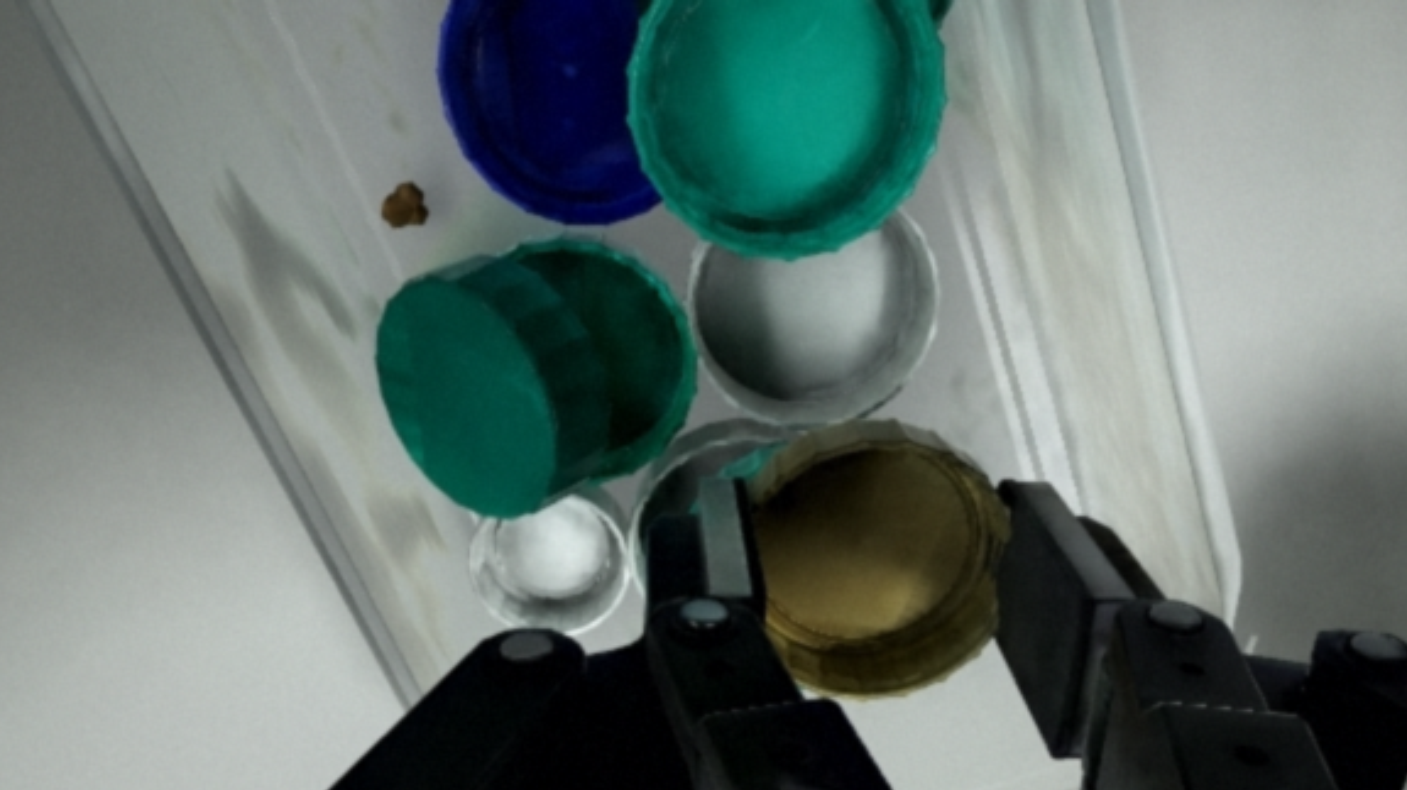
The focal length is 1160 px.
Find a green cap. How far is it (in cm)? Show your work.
Pixel: (493, 365)
Opposite edges: (441, 266), (545, 508)
Apparent span = sqrt((545 - 441)^2 + (508 - 266)^2) = 263 px
Actual span ≈ 3.8 cm
Distance = focal length * actual span / apparent span = 1160 * 3.8 / 263 = 16.8 cm
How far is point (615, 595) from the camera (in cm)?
20.1
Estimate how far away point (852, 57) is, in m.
0.15
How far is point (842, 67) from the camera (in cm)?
15.4
